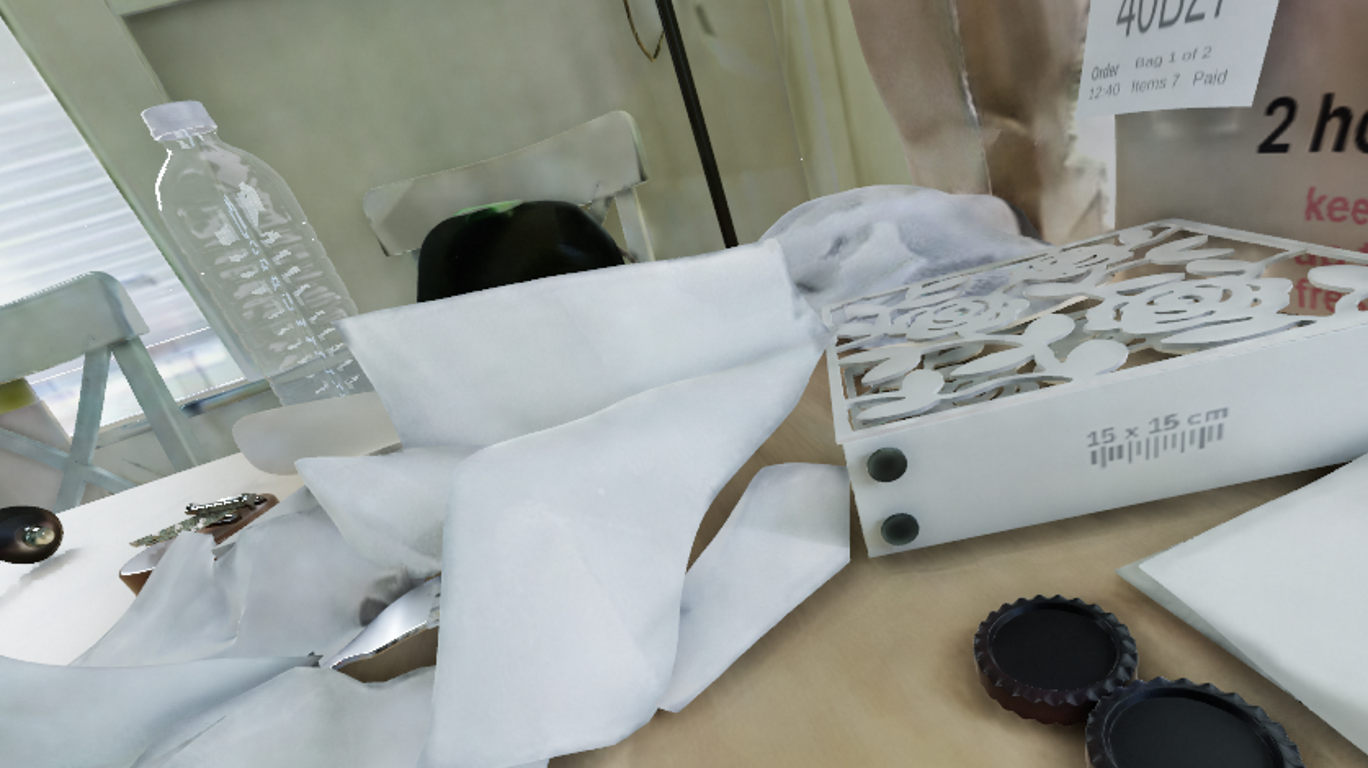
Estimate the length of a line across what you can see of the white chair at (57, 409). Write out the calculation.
Physical size ≈ 26.6 cm
Opposite edges: (20, 299), (84, 485)
Size in the image = √((84 - 20)² + (485 - 299)²) = 197 px
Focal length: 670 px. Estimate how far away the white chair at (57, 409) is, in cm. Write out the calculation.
Distance from the camera = focal length · physical size / size in the image = 670 · 26.6 / 197 = 90.5 cm
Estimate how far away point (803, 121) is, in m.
1.16
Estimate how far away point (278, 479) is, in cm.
42.4
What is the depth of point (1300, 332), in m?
0.16
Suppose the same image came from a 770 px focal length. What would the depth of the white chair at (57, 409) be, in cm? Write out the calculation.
Distance from the camera = focal length · physical size / size in the image = 770 · 26.6 / 197 = 104.0 cm
